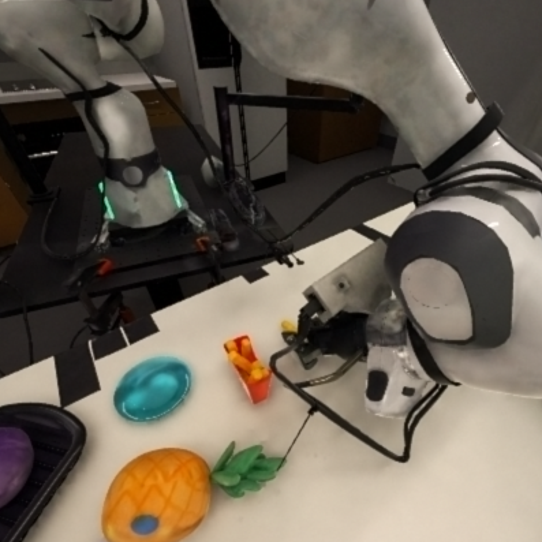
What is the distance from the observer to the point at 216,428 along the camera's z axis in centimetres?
36.5

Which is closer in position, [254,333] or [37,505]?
[37,505]

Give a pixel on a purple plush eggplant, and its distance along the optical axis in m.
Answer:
[0, 477], 0.293 m

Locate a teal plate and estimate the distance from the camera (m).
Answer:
(142, 387), 0.418 m

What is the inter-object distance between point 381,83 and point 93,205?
2.703ft

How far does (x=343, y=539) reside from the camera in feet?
0.863

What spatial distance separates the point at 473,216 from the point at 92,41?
61.2 centimetres

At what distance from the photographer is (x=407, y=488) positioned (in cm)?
29.3

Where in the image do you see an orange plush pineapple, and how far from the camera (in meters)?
(163,481), 0.252 meters

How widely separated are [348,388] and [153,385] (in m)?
0.283

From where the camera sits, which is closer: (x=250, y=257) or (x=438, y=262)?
(x=438, y=262)

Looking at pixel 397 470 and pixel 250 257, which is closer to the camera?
pixel 397 470

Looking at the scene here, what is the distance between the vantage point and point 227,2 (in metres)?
0.206

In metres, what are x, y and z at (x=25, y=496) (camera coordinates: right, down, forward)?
(-0.268, 0.257, 0.318)

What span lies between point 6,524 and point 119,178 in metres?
0.554

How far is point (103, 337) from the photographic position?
1.639 ft

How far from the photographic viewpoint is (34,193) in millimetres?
904

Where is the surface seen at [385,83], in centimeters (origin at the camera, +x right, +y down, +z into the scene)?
(10.0, -15.1, 25.5)

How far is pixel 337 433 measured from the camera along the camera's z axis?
0.347 meters

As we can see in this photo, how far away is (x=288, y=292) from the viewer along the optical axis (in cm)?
56.7
